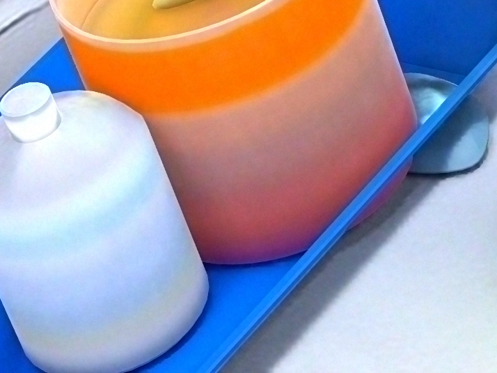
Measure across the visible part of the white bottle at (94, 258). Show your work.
True span ≈ 12.8 cm
Edge pixels: (17, 86), (142, 365)
Apparent span = √((142 - 17)² + (365 - 86)²) = 306 px
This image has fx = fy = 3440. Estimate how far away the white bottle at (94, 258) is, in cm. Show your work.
Depth = focal length · true span / apparent span = 3440 · 12.8 / 306 = 143.9 cm
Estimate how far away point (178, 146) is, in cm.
142.7
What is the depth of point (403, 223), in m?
1.460
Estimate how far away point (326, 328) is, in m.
1.420
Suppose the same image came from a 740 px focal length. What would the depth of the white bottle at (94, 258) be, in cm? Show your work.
Depth = focal length · true span / apparent span = 740 · 12.8 / 306 = 31.0 cm
